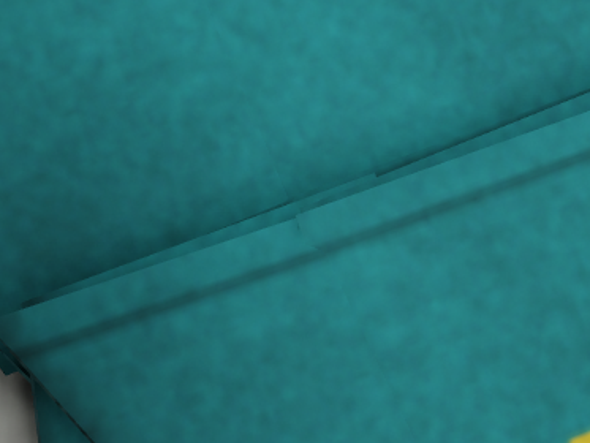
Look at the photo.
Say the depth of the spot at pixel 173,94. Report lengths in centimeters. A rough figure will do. Roughly 14cm from the viewpoint.
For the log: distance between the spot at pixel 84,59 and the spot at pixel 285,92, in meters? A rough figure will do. Roughly 0.03m in a straight line.
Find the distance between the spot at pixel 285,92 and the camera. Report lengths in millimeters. Close to 138mm.
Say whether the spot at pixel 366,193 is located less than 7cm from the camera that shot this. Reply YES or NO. NO
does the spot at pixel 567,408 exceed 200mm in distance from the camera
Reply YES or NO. NO
